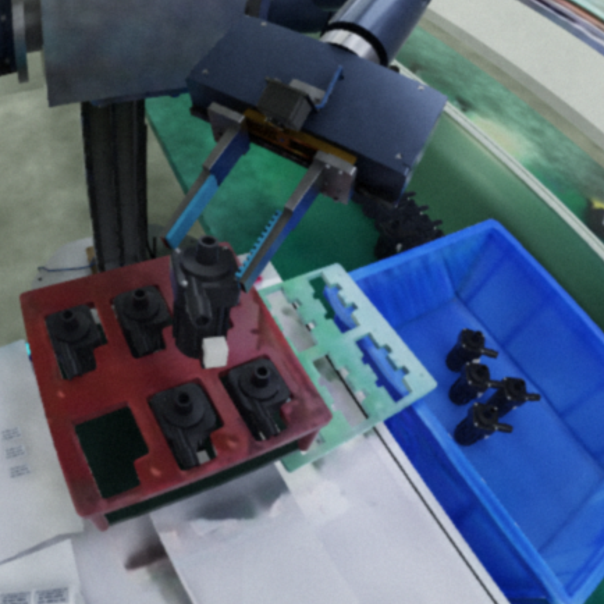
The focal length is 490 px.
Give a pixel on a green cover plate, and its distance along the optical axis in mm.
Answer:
(299,285), 563 mm

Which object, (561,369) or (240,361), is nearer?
(240,361)

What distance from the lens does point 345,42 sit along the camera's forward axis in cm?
29.8

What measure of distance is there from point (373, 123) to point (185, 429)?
24.1 centimetres

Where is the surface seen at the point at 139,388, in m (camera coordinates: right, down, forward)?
(-0.121, 0.067, 0.351)

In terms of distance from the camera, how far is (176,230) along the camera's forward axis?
276mm

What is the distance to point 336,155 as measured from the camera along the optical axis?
28.0 cm

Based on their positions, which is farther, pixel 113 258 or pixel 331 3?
pixel 113 258

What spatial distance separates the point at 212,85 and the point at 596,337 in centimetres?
62.7

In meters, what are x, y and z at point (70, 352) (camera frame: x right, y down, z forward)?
(-0.177, 0.042, 0.347)

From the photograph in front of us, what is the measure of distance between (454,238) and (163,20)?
1.708 ft

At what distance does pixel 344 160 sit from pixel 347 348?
0.916 feet

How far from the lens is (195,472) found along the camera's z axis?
322mm

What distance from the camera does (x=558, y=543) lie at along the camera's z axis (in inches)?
21.59

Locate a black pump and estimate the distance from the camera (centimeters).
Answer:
(202, 336), 30.5 centimeters

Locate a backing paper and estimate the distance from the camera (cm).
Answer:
[6,532], 35.6 cm

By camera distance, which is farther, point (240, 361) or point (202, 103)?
point (240, 361)

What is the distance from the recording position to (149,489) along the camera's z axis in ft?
1.01

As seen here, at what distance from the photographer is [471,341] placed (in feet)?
2.26

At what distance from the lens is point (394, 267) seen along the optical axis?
0.63 m
